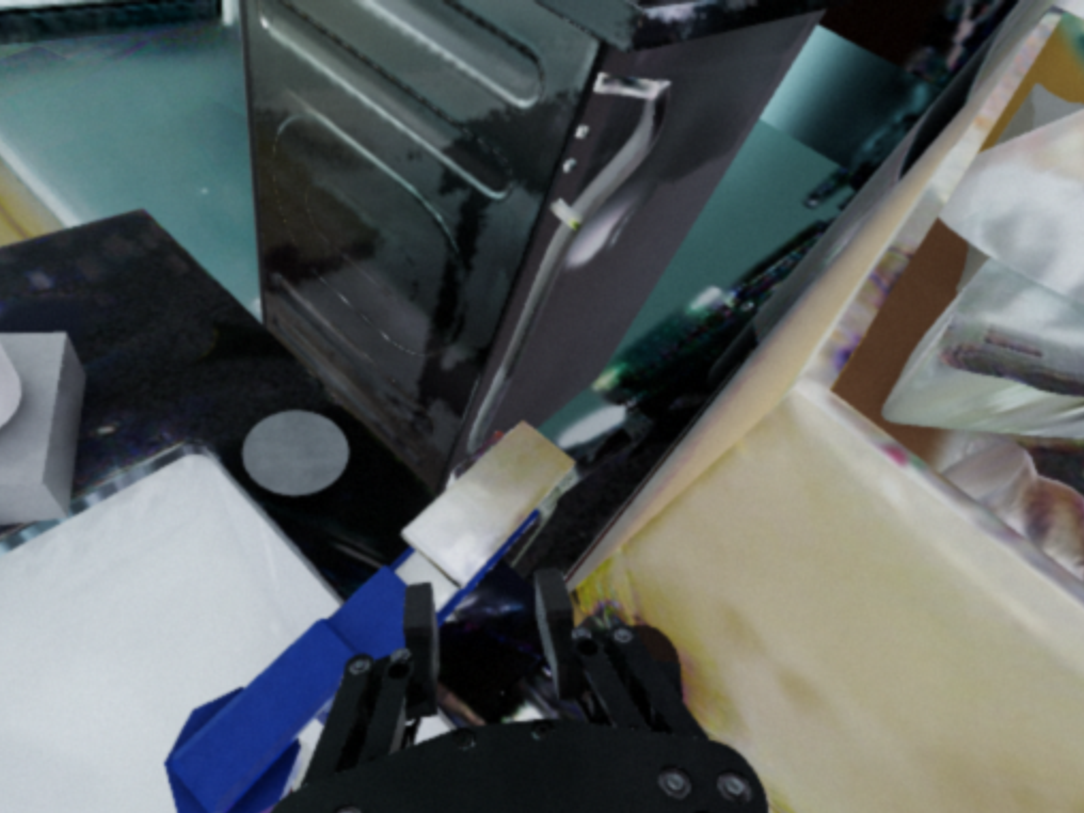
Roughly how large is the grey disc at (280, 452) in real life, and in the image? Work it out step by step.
Physical size ≈ 7.4 cm
Opposite edges: (243, 452), (347, 452)
Apparent size = 347 - 243 = 104 px
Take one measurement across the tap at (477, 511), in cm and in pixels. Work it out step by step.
Physical size ≈ 3.9 cm
Opposite edges: (448, 484), (507, 538)
Apparent size = sqrt((507 - 448)^2 + (538 - 484)^2) = 80 px
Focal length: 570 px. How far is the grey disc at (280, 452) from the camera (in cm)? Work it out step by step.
Distance from the camera = focal length * physical size / apparent size = 570 * 7.4 / 104 = 40.6 cm
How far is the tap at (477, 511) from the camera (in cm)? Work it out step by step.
Distance from the camera = focal length * physical size / apparent size = 570 * 3.9 / 80 = 27.8 cm
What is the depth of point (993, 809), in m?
0.251
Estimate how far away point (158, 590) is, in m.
0.475
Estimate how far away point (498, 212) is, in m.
0.581
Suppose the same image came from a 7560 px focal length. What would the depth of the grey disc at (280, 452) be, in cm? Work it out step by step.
Distance from the camera = focal length * physical size / apparent size = 7560 * 7.4 / 104 = 537.9 cm
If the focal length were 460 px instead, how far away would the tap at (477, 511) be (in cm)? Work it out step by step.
Distance from the camera = focal length * physical size / apparent size = 460 * 3.9 / 80 = 22.4 cm
